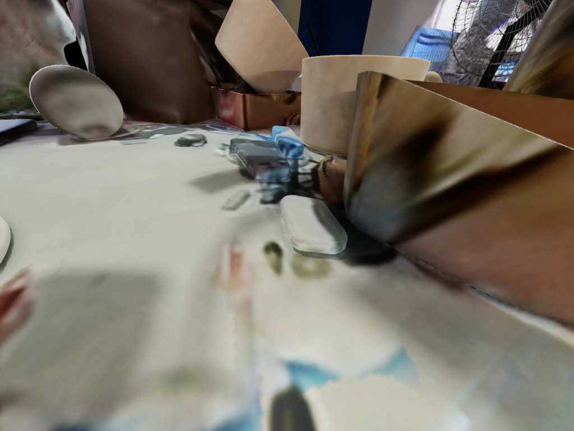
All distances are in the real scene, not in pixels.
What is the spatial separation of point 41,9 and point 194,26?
0.608ft

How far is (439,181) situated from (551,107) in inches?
4.72

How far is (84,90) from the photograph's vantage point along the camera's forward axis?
0.18 meters

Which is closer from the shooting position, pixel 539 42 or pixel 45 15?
pixel 539 42

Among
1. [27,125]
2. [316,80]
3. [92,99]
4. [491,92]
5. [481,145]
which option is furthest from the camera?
[27,125]

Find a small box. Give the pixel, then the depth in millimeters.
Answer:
[239, 104], 243 millimeters

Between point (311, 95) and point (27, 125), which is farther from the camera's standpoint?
point (27, 125)

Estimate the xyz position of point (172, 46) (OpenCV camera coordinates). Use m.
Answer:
(-0.156, -0.231, 0.263)

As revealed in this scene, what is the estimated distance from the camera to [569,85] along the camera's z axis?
11.3 centimetres

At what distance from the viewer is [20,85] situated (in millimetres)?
263

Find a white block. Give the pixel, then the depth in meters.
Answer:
[320,223], 0.080 meters

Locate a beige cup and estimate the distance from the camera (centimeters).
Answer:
(255, 37), 20.9 centimeters

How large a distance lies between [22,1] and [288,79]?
1.047 ft

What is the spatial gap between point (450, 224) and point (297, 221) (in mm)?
52

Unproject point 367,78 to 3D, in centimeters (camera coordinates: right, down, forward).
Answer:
(2.8, -4.8, 6.7)

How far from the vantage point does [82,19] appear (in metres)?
0.28

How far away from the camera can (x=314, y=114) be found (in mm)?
175

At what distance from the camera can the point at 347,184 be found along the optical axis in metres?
0.10

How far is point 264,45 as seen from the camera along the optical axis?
0.21m

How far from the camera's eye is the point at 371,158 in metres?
0.07
